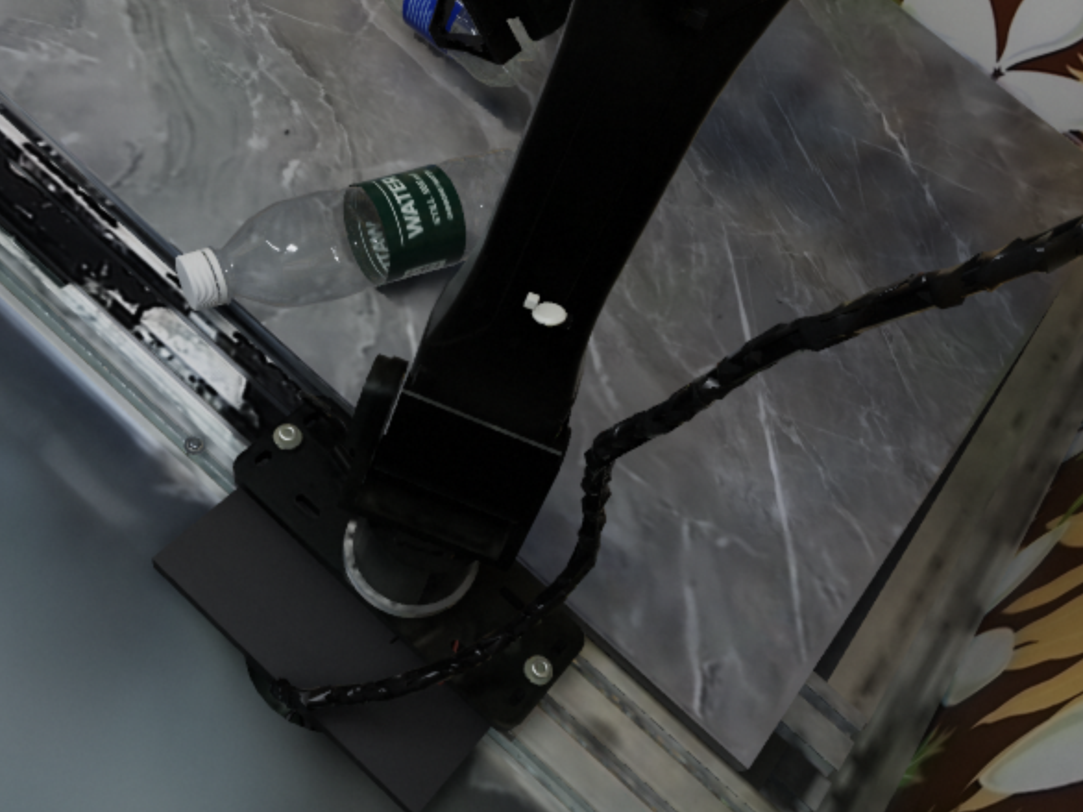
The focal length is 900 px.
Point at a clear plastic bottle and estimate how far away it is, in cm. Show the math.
Position in the image: (296, 232)
Endpoints: (358, 183), (383, 284)
Span in pixels = sqrt((383 - 358)^2 + (284 - 183)^2) = 104 px
True span: about 6.0 cm
Distance = focal length * true span / span in pixels = 900 * 6.0 / 104 = 51.9 cm
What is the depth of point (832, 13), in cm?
81.1
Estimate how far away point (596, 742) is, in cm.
48.5
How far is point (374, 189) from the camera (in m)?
0.518
